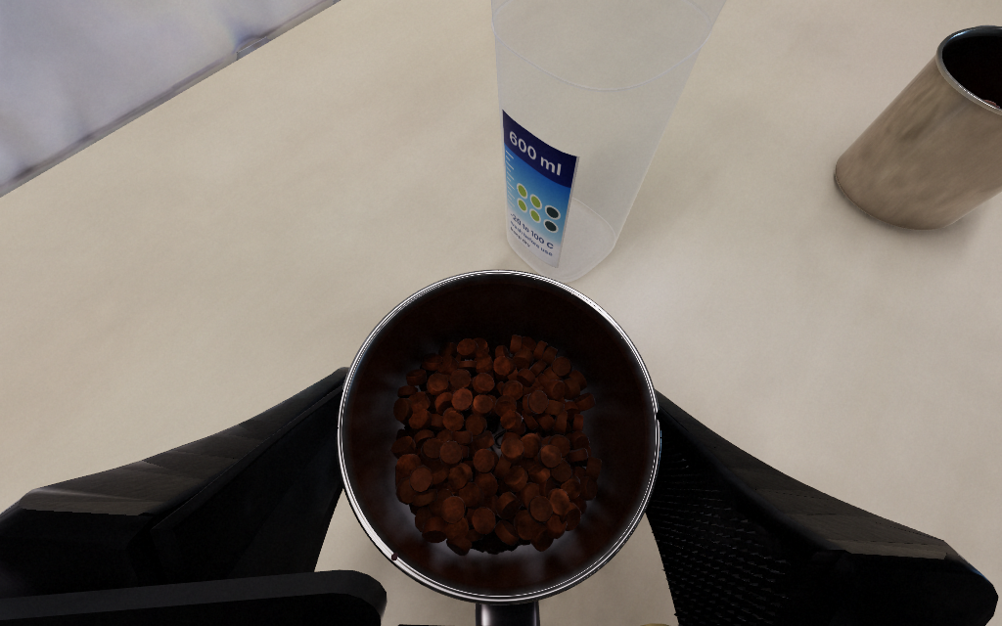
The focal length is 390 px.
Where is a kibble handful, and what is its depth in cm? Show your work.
Position in the image: (426, 470)
Edge pixels: (395, 492), (496, 492)
Apparent size = 496 - 395 = 101 px
True size ≈ 3.1 cm
Distance = focal length · true size / apparent size = 390 · 3.1 / 101 = 12.0 cm
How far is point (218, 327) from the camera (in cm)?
23.3
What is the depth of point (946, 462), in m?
0.19
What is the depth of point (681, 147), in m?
0.29
